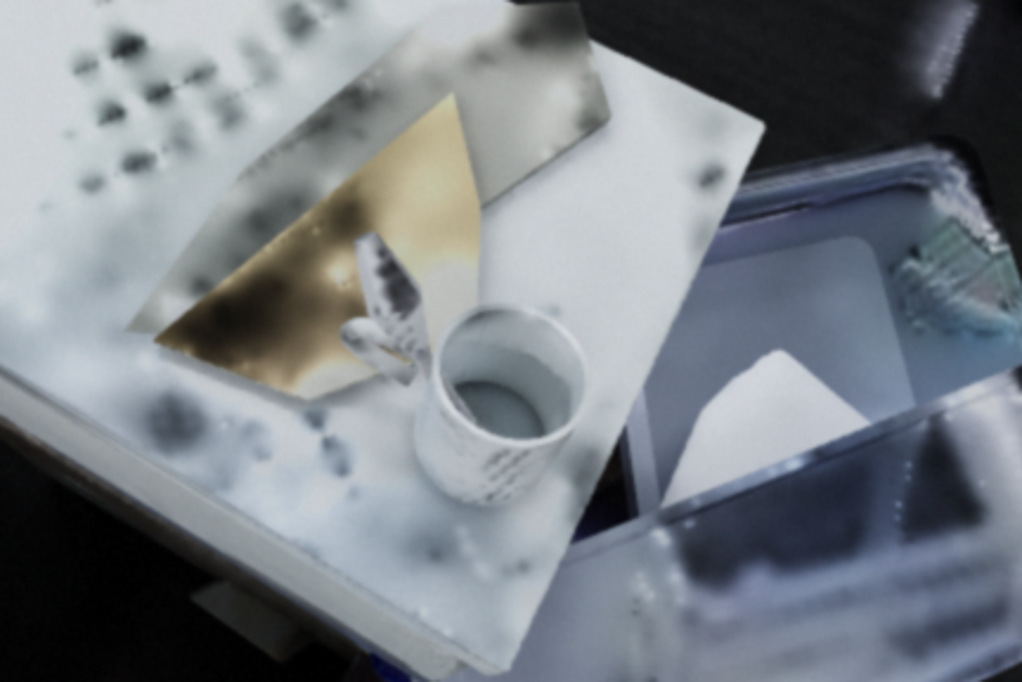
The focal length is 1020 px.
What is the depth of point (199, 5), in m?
0.617
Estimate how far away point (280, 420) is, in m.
0.508
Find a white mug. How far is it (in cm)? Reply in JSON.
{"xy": [540, 356], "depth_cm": 47.8}
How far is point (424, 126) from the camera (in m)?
0.568
